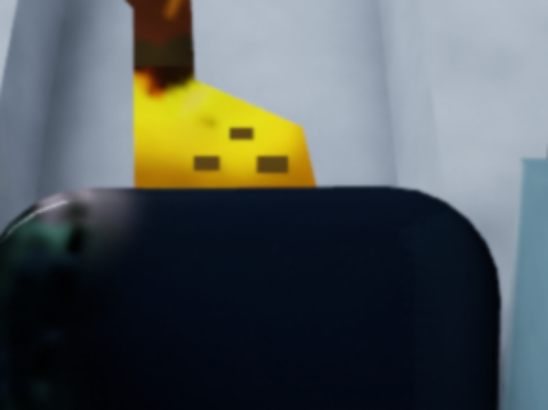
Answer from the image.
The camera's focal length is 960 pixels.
(1) Check whether the distance from the camera to the surface at <458, 382> exceeds 5.4 cm.
Solution: yes
(2) How much extra distance from the camera does the surface at <428, 119> have compared with the surface at <34, 292> in cm? No need to be exact.
Solution: approximately 5 cm
(3) Determine the additional camera distance of the surface at <255, 49> over the surface at <409, 369>. Give it in cm. No need to be exact.
Solution: approximately 7 cm
